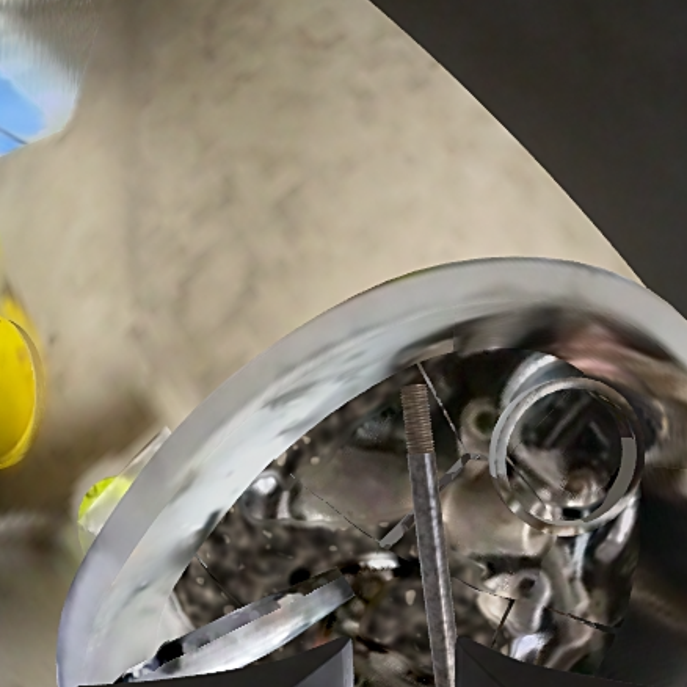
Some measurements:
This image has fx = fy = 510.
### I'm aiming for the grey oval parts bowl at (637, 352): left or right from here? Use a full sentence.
The side of the gripper that the grey oval parts bowl at (637, 352) is on is the right.

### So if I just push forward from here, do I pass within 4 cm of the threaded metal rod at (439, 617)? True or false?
True.

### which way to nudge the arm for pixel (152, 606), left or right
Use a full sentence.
Relative to my fingers, pixel (152, 606) is on my left.

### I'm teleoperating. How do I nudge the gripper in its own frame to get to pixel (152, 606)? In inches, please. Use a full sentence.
The fingertips will meet pixel (152, 606) after a gripper-frame move of 3.8 in to the left, 1.0 in down and 2.4 in forward.

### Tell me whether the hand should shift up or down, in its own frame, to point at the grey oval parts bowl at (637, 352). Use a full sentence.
For pointing at the grey oval parts bowl at (637, 352), the required vertical shift in the gripper's own frame is up.

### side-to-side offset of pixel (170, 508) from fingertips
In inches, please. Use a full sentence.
The lateral offset of pixel (170, 508) from the gripper fingertips is 2.8 in to the left.

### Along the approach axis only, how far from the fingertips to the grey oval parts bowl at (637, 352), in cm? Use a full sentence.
The gripper's remaining advance to be level with the grey oval parts bowl at (637, 352) is 4.4 cm.

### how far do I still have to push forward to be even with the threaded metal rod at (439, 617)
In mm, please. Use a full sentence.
To be level with the threaded metal rod at (439, 617), the gripper must still advance 54 mm.

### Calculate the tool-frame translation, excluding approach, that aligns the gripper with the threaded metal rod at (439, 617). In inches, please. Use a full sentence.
To center the threaded metal rod at (439, 617) on the tool axis, the gripper moves 0.4 in to the right and 0.6 in down.

